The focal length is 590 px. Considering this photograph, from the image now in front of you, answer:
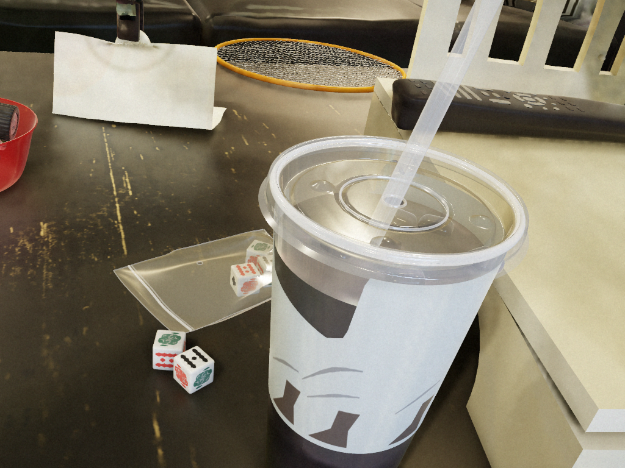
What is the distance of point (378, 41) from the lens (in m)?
1.312

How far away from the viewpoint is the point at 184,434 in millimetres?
290

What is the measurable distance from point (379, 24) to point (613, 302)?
3.754 feet

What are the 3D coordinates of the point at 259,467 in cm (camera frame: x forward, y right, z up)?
(28.0, -2.5, -11.1)

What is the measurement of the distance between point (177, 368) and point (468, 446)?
0.521 ft

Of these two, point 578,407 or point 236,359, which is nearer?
point 578,407

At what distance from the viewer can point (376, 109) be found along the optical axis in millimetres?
561

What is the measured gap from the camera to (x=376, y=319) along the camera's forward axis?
178mm

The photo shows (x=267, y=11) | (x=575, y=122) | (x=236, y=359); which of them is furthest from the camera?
(x=267, y=11)

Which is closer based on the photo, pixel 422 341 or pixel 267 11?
pixel 422 341

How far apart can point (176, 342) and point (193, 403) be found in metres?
0.035

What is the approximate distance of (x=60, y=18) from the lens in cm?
107.1

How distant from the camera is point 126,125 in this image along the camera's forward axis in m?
0.606

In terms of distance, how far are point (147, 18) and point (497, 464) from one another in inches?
42.27

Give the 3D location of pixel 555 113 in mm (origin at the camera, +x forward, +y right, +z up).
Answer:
(451, 186, 93)

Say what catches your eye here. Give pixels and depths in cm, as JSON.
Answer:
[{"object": "drinking straw", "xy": [471, 38], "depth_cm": 17.2}, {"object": "small clear bag", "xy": [174, 280], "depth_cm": 37.4}, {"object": "white die", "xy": [196, 375], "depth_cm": 30.7}, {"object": "white paper", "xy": [80, 67], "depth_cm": 59.7}, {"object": "orange badminton racket", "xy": [336, 89], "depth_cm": 78.0}]

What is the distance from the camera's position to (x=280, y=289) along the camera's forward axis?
0.201 metres

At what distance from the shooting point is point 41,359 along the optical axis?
0.318 meters
